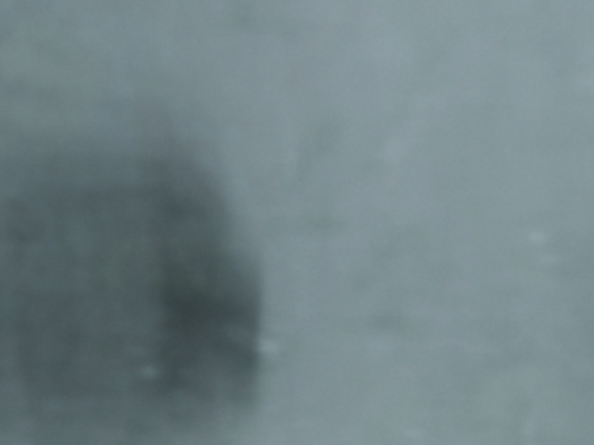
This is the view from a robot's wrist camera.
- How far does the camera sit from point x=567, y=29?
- 5.7 inches
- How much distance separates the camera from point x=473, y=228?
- 6.1 inches
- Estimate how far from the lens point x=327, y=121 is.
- 6.0 inches
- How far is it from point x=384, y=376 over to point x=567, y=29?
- 2.5 inches
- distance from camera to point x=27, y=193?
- 6.5 inches
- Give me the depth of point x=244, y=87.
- 6.1 inches
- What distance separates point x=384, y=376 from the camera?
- 6.4 inches
